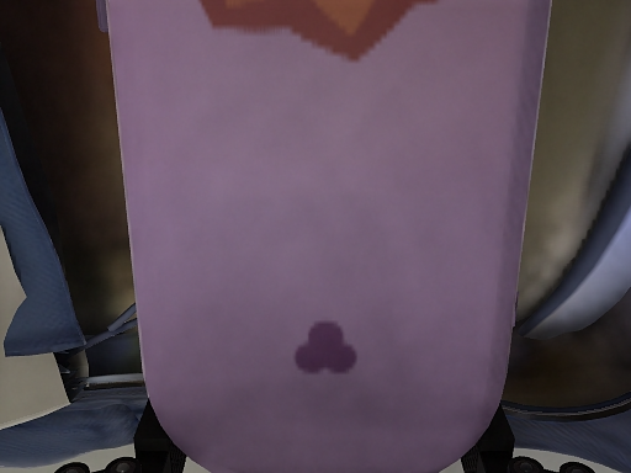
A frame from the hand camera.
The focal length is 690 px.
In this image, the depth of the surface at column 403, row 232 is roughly 13.1 cm.
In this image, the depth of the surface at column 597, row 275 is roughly 22.1 cm.
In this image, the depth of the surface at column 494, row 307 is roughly 13.6 cm.
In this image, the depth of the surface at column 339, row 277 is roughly 13.4 cm.
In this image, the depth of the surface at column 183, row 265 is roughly 13.3 cm.
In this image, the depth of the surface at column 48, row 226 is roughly 18.7 cm.
